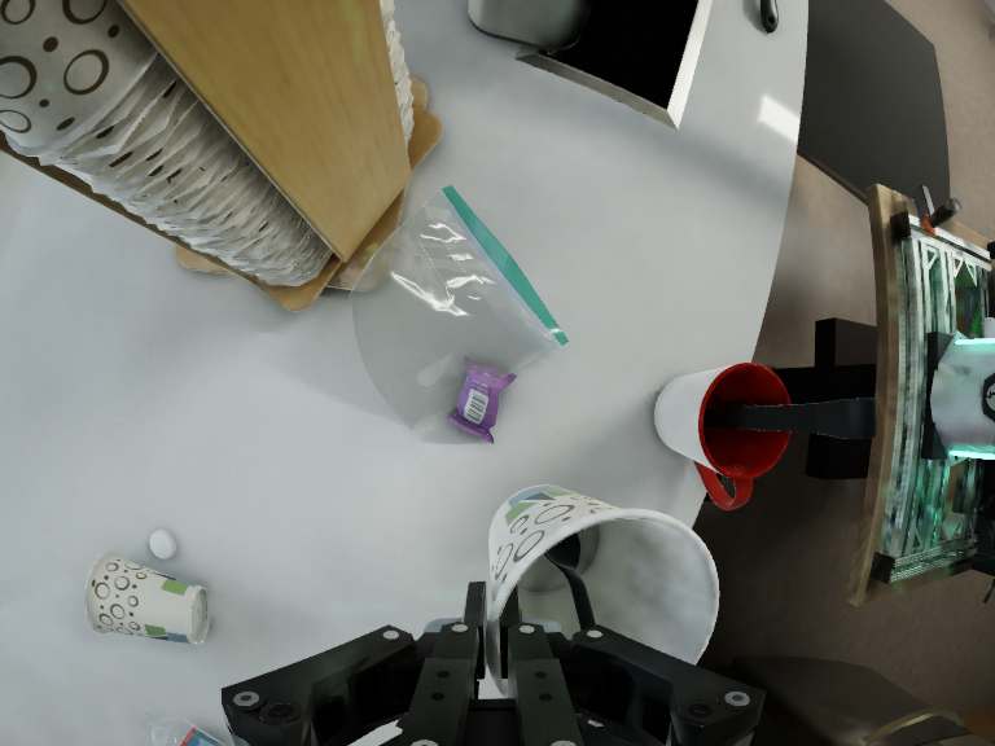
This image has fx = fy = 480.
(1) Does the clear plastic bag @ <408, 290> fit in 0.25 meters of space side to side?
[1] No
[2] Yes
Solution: 2
